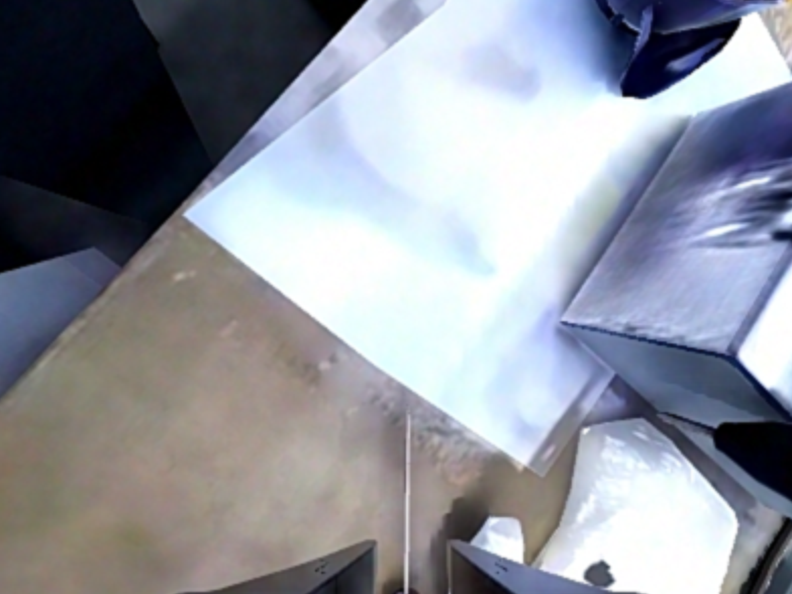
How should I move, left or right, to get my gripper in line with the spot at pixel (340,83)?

left

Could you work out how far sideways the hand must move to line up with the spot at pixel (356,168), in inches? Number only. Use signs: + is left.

0.8

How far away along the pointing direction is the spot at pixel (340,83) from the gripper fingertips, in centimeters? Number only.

1.1

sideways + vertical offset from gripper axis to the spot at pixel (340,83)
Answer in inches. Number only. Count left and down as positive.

1.1, -6.5

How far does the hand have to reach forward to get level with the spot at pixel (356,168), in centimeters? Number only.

1.6

